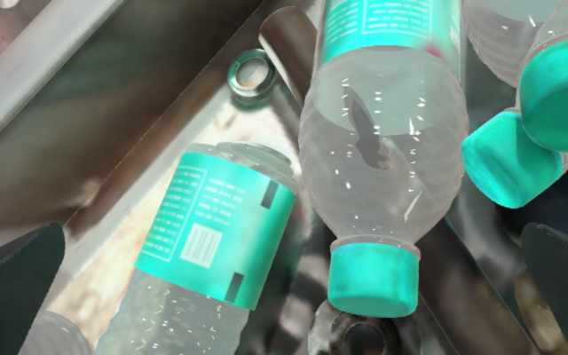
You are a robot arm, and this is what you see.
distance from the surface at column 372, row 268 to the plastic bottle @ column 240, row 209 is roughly 72 mm
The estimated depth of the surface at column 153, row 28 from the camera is 245 mm.
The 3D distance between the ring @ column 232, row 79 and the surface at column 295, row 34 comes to 48 mm.
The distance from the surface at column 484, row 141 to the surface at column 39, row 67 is 181 mm.
